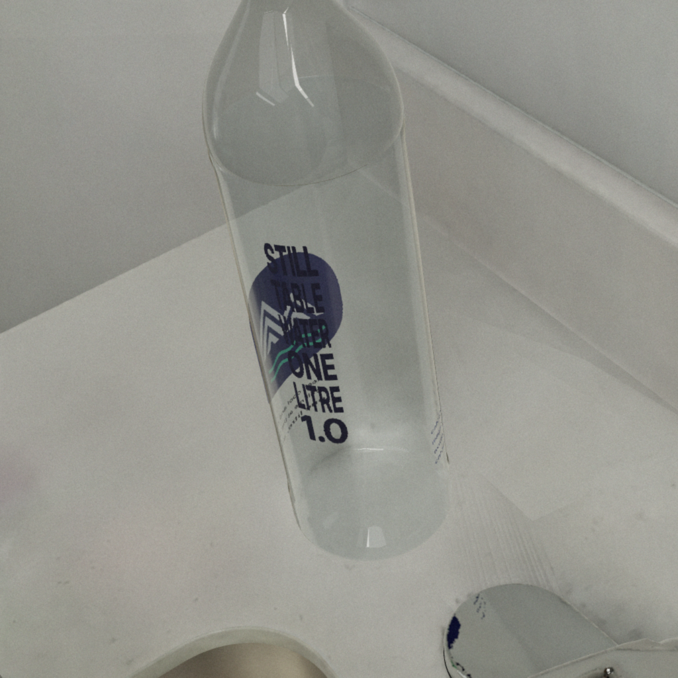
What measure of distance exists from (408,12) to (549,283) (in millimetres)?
163

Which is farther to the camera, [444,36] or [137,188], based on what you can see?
[137,188]

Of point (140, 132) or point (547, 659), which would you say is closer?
point (547, 659)

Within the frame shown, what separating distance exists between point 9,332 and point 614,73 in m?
0.36

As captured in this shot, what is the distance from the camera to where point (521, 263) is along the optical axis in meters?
0.74

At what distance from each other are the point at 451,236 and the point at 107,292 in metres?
0.19

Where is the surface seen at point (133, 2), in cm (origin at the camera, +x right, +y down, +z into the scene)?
(-12.1, -19.7, 84.3)

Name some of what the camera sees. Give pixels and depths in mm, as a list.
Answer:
- clear water bottle (387, 492): 599 mm

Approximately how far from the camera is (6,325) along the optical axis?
41.44 inches

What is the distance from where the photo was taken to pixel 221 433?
2.316 ft

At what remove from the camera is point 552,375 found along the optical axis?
2.309 feet

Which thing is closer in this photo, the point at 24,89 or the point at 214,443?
the point at 214,443

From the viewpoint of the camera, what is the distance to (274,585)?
24.77 inches

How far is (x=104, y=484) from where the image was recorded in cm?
69.1

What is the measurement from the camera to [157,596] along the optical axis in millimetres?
634

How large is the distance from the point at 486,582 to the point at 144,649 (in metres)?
0.15

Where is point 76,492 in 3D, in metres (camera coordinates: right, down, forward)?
(-0.126, 0.074, 0.689)

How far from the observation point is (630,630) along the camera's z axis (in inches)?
23.05
